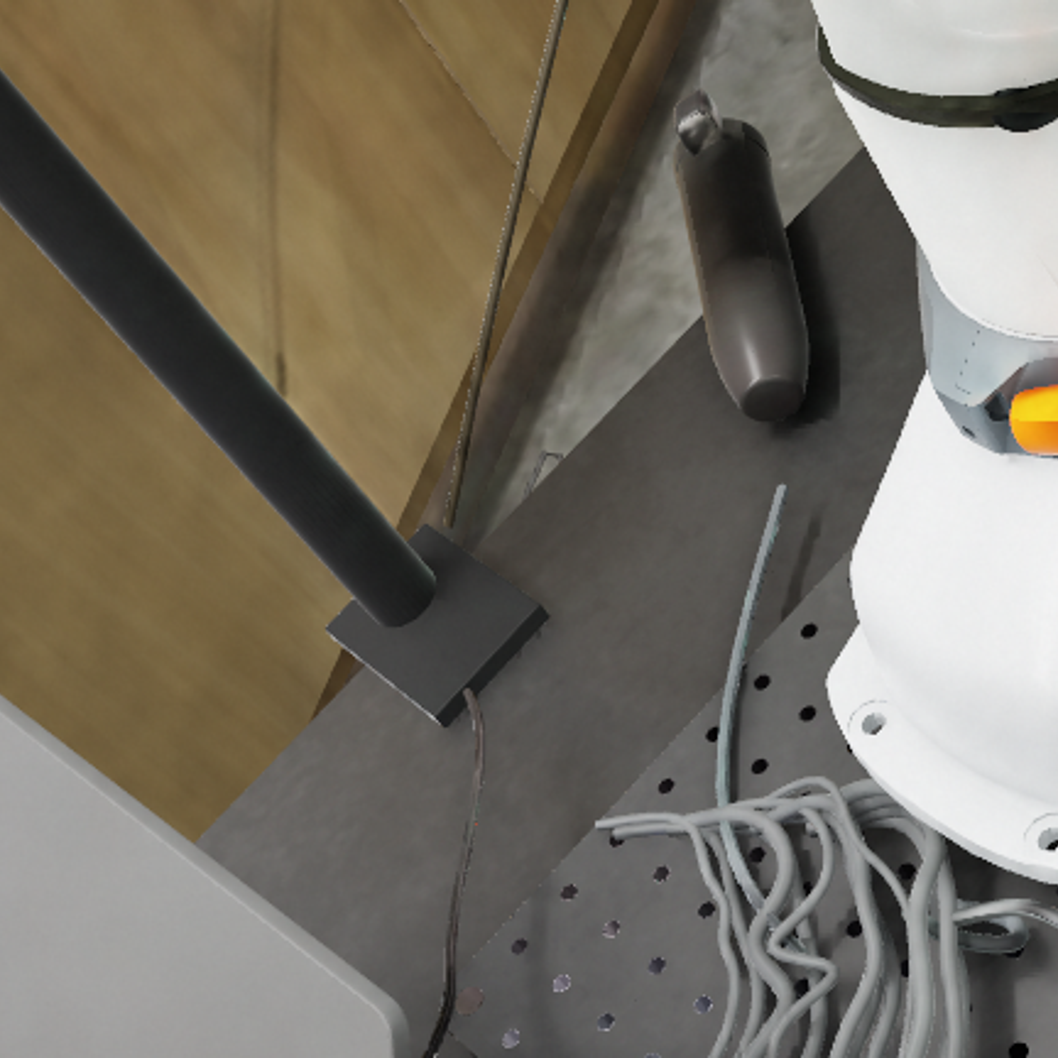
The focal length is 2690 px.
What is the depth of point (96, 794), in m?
0.602
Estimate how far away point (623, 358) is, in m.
2.317
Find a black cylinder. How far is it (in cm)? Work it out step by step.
Pixel: (770, 314)
Opposite edges: (693, 264), (788, 244)
Span in pixels = sqrt((788 - 693)^2 + (264 - 244)^2) = 97 px
Actual span: about 3.9 cm
Distance from the camera = focal length * actual span / span in pixels = 2690 * 3.9 / 97 = 108.2 cm
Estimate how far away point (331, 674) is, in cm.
207.8
